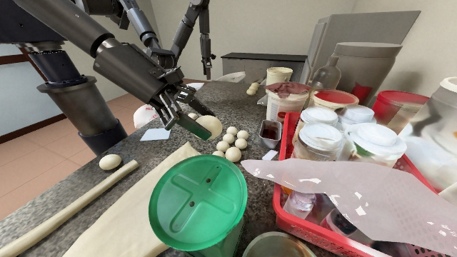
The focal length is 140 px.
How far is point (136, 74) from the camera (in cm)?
20.4
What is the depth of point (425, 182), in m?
0.33
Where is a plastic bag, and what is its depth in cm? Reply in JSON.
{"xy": [358, 193], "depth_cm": 25.5}
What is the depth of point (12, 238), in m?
0.35
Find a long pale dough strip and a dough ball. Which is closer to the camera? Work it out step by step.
Long pale dough strip: pixel (21, 244), depth ~ 32.2 cm
Dough ball: pixel (209, 120), depth ~ 28.2 cm
Compare the depths: 28.2 < 32.2
Answer: dough ball
